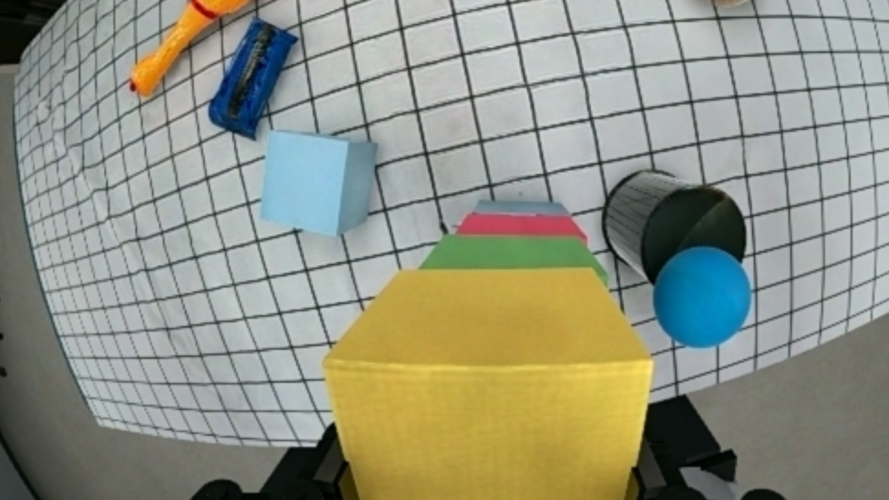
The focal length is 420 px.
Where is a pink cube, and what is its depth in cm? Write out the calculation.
Location: (564, 228)
Opposite edges: (462, 221), (581, 231)
Size in pixels = √((581 − 462)² + (231 − 221)²) = 119 px
Physical size ≈ 7.3 cm
Depth = focal length × physical size / size in pixels = 420 × 7.3 / 119 = 25.8 cm
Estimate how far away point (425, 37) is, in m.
0.33
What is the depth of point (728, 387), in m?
1.19
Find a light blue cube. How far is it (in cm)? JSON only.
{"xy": [335, 165], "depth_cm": 27.9}
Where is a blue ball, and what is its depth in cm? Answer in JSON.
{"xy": [703, 295], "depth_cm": 20.5}
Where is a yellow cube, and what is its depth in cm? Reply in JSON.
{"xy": [531, 453], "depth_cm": 8.3}
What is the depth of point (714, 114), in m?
0.34
